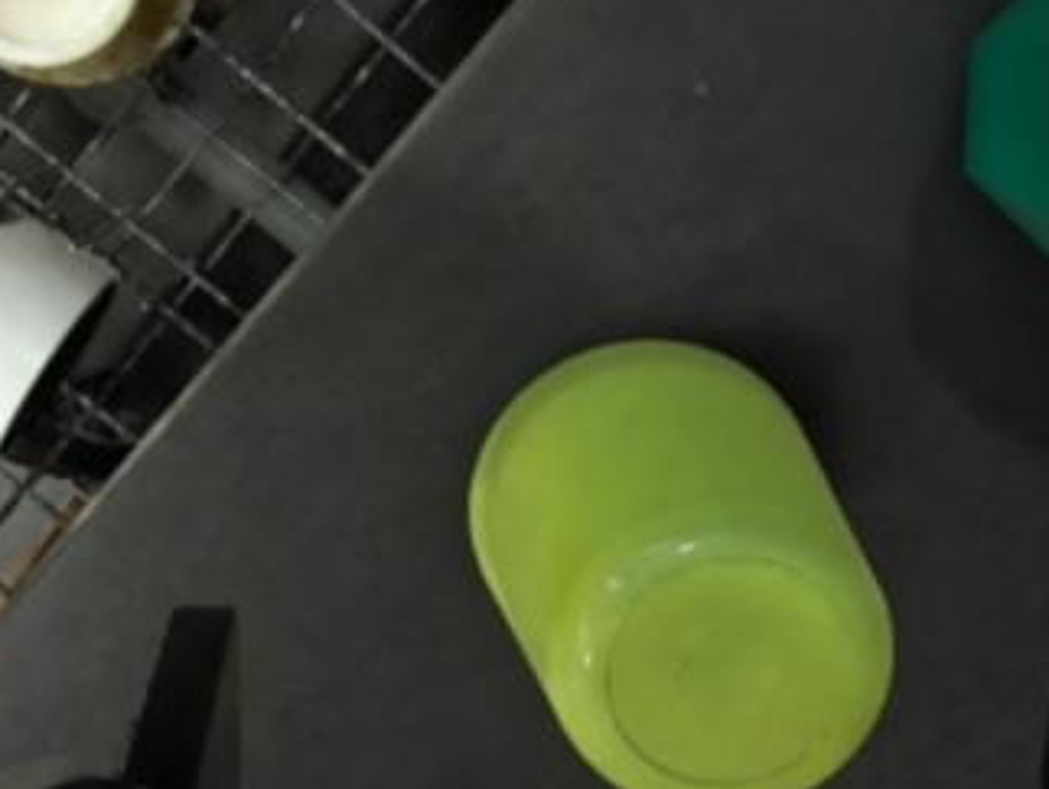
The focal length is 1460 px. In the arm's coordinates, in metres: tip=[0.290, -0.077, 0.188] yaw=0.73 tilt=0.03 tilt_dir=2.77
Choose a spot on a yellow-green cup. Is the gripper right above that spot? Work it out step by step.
Yellow-green cup: pixel (675, 513)
Spot straight below the gripper: (510, 338)
Gap right in the picture: about 0.021 m
Gap up in the picture: about -0.011 m
Picture right, in the arm's axes = (cos(yaw), sin(yaw)) = (cos(0.73), sin(0.73)) = (0.745, 0.667)
Picture up, in the arm's axes = (-sin(yaw), cos(yaw)) = (-0.667, 0.745)
Move = gap right * picture right + gap up * picture up = 0.021 * (0.745, 0.667) + (-0.011) * (-0.667, 0.745) = (0.023, 0.006) m
Goal = tip + move = (0.290, -0.077) + (0.023, 0.006) = (0.313, -0.071) m
Distance to move = sqrt(0.023^2 + 0.006^2) = 0.024 m
Lined up (within 0.02 m)? 0.024 >= 0.02, so no
